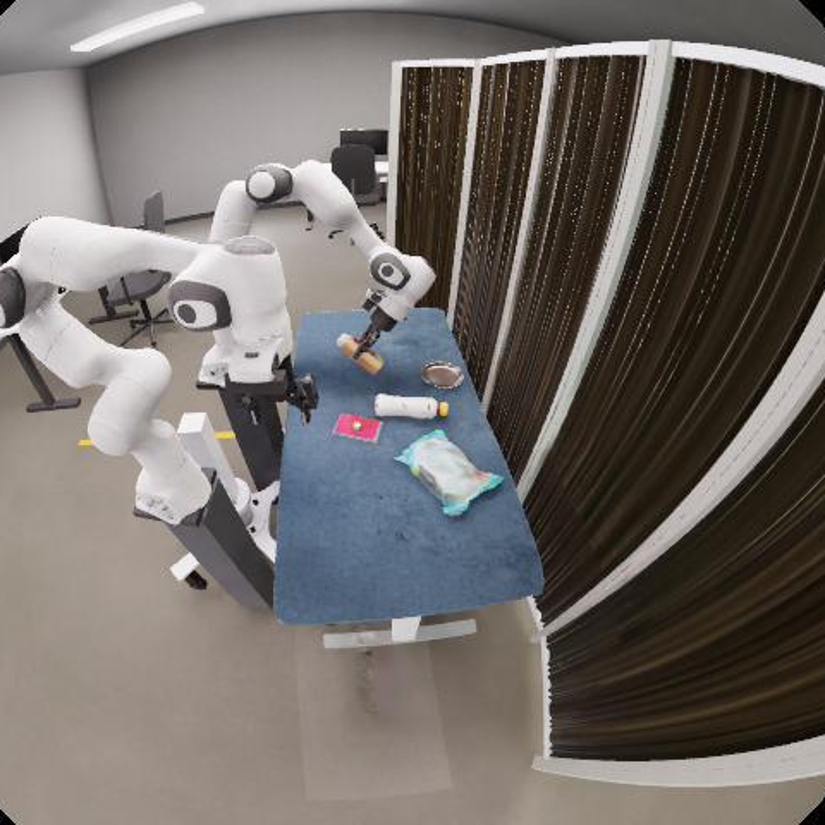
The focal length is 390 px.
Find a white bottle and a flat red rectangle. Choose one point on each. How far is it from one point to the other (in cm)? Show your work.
White bottle: at (392, 404), depth: about 109.7 cm
Flat red rectangle: at (370, 432), depth: about 108.1 cm
Gap across the image: about 9.8 cm
Depth gap = 109.7 - 108.1 = 1.6 cm
Total distance = sqrt(gap across the image^2 + depth gap^2) = sqrt(9.8^2 + 1.6^2) = 9.9 cm
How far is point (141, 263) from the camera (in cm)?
51.0
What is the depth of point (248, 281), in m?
0.454
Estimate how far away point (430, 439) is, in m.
1.050
